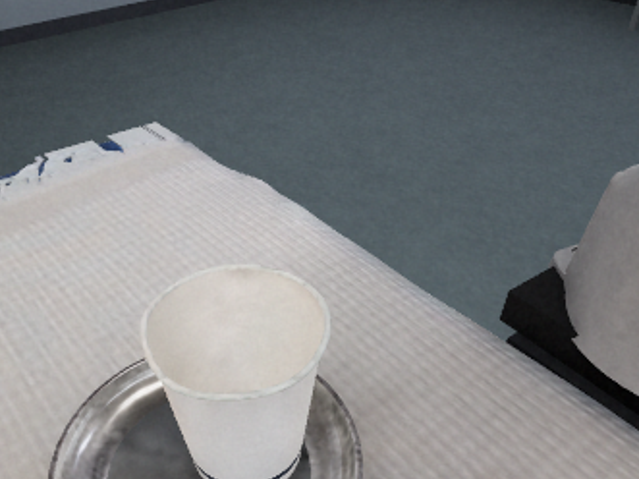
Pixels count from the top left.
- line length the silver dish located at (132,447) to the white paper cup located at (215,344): 3 inches
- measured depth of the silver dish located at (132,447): 11 inches
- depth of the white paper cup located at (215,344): 11 inches
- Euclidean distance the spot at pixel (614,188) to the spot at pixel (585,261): 2 inches
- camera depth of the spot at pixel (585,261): 16 inches
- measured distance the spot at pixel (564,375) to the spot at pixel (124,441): 11 inches
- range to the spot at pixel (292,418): 9 inches
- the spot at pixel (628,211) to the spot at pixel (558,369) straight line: 4 inches
